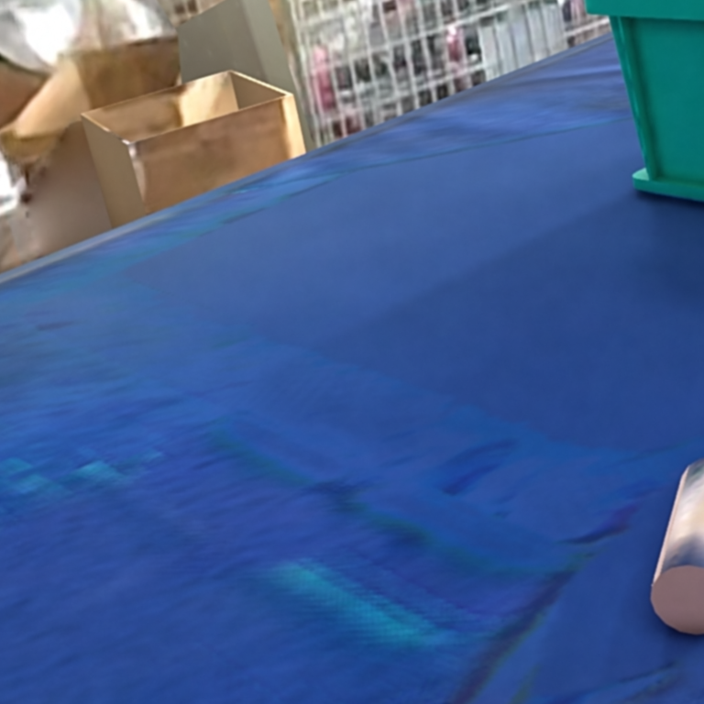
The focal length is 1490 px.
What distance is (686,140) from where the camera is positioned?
3.246ft

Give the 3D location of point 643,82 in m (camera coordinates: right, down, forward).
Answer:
(0.195, -0.179, 0.995)

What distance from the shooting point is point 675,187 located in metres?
1.007

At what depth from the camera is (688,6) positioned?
918mm

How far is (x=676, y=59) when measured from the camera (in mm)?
962

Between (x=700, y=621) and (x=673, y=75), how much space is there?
19.62 inches

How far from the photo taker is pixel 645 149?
1012 mm

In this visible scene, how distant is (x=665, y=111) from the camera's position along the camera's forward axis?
3.254 ft

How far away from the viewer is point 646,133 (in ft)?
3.309

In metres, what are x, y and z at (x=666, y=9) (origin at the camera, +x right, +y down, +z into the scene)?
(0.197, -0.214, 0.933)

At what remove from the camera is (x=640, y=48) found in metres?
0.982

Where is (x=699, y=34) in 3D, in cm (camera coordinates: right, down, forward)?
(21.9, -19.9, 93.6)

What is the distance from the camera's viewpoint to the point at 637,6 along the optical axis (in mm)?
952
